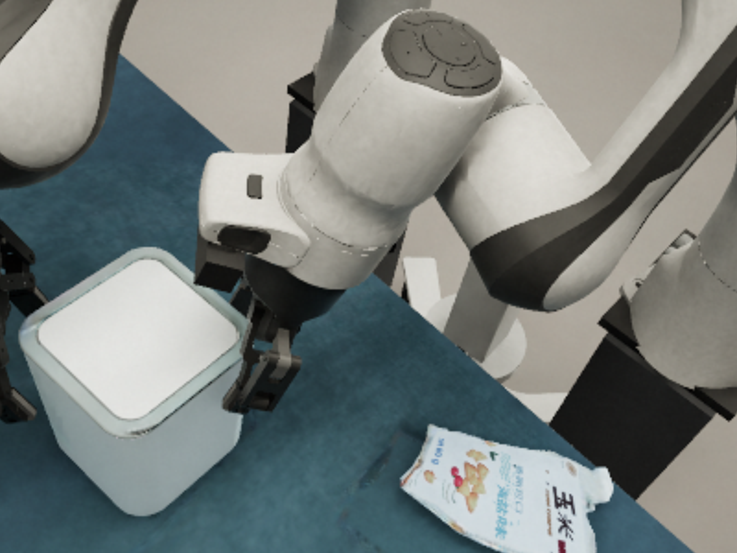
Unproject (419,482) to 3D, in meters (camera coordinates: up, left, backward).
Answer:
(-0.186, -0.046, -0.762)

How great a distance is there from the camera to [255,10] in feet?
7.948

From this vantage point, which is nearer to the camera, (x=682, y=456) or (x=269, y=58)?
(x=682, y=456)

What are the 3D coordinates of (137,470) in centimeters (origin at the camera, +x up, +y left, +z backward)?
(-15.0, 17.8, -65.2)

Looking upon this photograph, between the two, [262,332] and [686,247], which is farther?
[686,247]

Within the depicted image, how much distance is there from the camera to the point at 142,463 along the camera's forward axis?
25.35 inches

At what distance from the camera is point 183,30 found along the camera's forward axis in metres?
2.317

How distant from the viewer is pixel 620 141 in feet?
1.556

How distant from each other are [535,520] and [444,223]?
129.8 cm

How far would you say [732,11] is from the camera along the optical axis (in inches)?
16.87

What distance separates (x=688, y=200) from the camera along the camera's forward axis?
218.2 centimetres

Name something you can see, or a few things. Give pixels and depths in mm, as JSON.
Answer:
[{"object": "white snack bag", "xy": [538, 526], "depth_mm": 751}, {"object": "white bin", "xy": [135, 474], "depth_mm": 657}]

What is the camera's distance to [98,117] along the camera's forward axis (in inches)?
18.03

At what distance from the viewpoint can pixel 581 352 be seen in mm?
1821

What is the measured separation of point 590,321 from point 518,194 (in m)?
1.442

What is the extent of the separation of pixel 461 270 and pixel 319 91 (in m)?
0.915

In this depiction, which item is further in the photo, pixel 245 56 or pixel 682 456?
pixel 245 56

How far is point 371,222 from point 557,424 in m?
0.651
